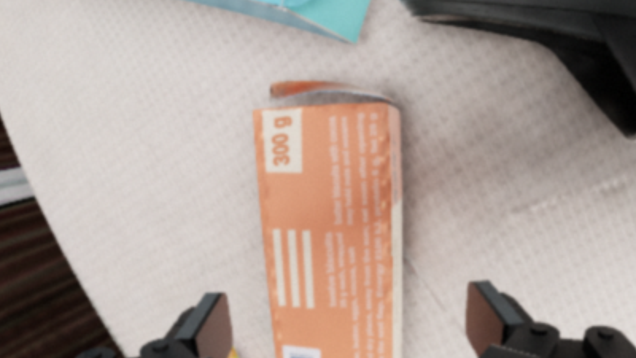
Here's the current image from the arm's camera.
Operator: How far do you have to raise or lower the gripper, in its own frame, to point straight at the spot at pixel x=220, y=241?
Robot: down 0.028 meters
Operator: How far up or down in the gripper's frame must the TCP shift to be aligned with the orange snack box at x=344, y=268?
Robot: down 0.024 meters
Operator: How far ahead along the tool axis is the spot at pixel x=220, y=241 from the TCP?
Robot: around 0.182 meters
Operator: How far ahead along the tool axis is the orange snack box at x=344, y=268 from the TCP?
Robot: around 0.110 meters
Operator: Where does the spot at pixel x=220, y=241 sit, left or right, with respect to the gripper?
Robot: left
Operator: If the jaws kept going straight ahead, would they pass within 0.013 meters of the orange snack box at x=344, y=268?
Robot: no
